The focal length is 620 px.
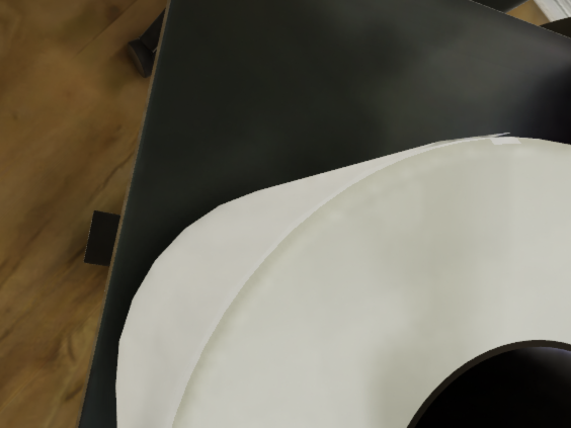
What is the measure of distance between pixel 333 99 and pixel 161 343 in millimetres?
125

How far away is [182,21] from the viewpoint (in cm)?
18.7

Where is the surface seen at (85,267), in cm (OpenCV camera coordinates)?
(-28.4, 7.6, 88.3)

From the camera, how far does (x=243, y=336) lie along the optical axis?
0.075 meters

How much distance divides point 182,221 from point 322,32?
0.076 m

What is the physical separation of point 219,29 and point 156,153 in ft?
0.141

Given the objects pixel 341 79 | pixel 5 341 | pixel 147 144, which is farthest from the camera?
pixel 5 341

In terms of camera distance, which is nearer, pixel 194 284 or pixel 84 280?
pixel 194 284

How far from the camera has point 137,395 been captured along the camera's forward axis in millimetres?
102

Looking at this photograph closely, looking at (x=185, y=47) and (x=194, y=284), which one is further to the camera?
(x=185, y=47)

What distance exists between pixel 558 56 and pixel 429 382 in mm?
189

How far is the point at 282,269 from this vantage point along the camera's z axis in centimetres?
7.7

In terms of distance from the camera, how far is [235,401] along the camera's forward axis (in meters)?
0.075

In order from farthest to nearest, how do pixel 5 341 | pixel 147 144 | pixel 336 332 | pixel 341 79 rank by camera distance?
1. pixel 5 341
2. pixel 341 79
3. pixel 147 144
4. pixel 336 332

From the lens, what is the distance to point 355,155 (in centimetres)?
20.4

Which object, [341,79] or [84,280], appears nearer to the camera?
[341,79]

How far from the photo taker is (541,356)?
0.106 metres

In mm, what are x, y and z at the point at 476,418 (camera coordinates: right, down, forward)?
(43, 46, 138)

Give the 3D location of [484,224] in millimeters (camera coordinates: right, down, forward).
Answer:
(27, 1, 85)

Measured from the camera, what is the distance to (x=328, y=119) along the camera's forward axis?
20.1 cm

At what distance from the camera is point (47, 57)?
0.872m

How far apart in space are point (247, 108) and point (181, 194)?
34 mm

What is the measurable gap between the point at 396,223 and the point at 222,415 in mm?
33
